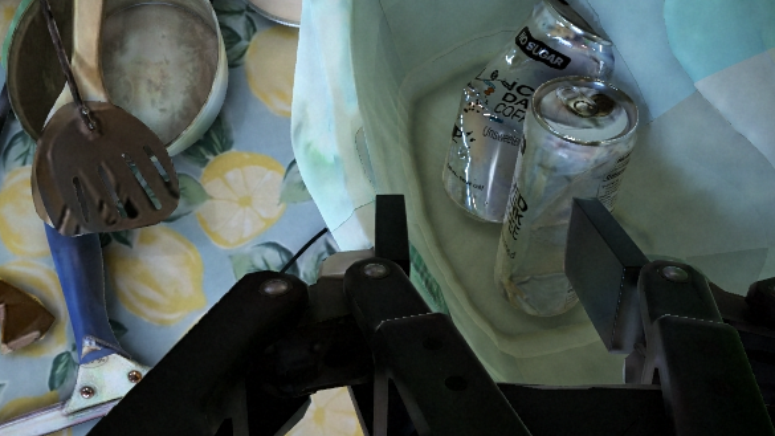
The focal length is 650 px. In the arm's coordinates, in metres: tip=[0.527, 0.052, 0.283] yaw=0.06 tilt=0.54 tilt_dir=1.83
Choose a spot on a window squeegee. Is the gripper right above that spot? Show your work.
Window squeegee: pixel (110, 379)
Going straight down, the gripper lands at: (463, 256)
Gap right in the image: about -0.248 m
Gap up in the image: about -0.087 m
Image right, in the arm's axes = (cos(yaw), sin(yaw)) = (cos(0.06), sin(0.06)) = (0.998, 0.060)
Image up, in the arm's axes = (-sin(yaw), cos(yaw)) = (-0.060, 0.998)
Move = gap right * image right + gap up * image up = -0.248 * (0.998, 0.060) + (-0.087) * (-0.060, 0.998) = (-0.242, -0.102) m
Target = tip + move = (0.527, 0.052) + (-0.242, -0.102) = (0.285, -0.050) m
Distance to move = sqrt((-0.242)^2 + (-0.102)^2) = 0.263 m
Lined up (within 0.02 m)? 0.263 >= 0.02, so no
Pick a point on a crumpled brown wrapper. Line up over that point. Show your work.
Crumpled brown wrapper: pixel (13, 314)
Going straight down, the gripper lands at: (463, 256)
Gap right in the image: about -0.327 m
Gap up in the image: about -0.043 m
Image right, in the arm's axes = (cos(yaw), sin(yaw)) = (cos(0.06), sin(0.06)) = (0.998, 0.060)
Image up, in the arm's axes = (-sin(yaw), cos(yaw)) = (-0.060, 0.998)
Move = gap right * image right + gap up * image up = -0.327 * (0.998, 0.060) + (-0.043) * (-0.060, 0.998) = (-0.324, -0.063) m
Target = tip + move = (0.527, 0.052) + (-0.324, -0.063) = (0.203, -0.011) m
Distance to move = sqrt((-0.324)^2 + (-0.063)^2) = 0.330 m
Lined up already (within 0.02 m)? 0.330 >= 0.02, so no
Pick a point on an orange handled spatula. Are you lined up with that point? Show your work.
Orange handled spatula: pixel (78, 146)
Going straight down, the gripper lands at: (463, 256)
Gap right in the image: about -0.260 m
Gap up in the image: about 0.072 m
Image right, in the arm's axes = (cos(yaw), sin(yaw)) = (cos(0.06), sin(0.06)) = (0.998, 0.060)
Image up, in the arm's axes = (-sin(yaw), cos(yaw)) = (-0.060, 0.998)
Move = gap right * image right + gap up * image up = -0.260 * (0.998, 0.060) + 0.072 * (-0.060, 0.998) = (-0.264, 0.056) m
Target = tip + move = (0.527, 0.052) + (-0.264, 0.056) = (0.263, 0.108) m
Distance to move = sqrt((-0.264)^2 + 0.056^2) = 0.270 m
Lined up (within 0.02 m)? 0.270 >= 0.02, so no
